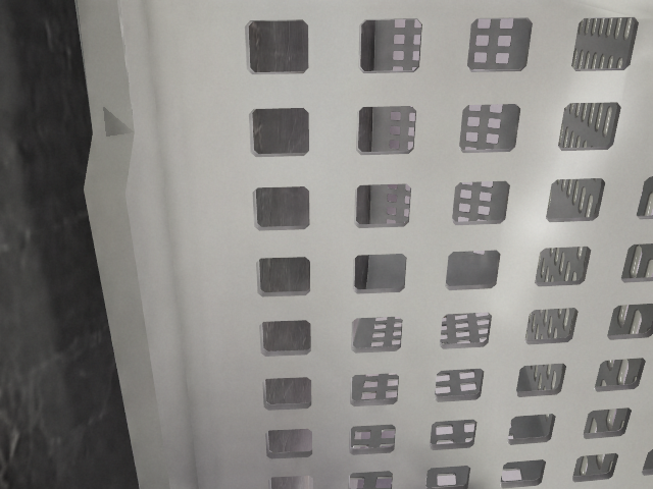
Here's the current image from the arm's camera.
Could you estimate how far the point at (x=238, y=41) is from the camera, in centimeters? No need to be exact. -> Roughly 6 centimeters from the viewpoint.
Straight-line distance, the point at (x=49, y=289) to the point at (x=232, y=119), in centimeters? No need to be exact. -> It's about 5 centimeters.
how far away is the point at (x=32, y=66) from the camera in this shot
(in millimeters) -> The camera is 80 millimeters from the point at (x=32, y=66).
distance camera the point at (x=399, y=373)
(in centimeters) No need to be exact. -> 8 centimeters.
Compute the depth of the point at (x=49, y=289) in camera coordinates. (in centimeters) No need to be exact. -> 9 centimeters, roughly.
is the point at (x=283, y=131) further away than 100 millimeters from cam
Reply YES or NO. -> YES
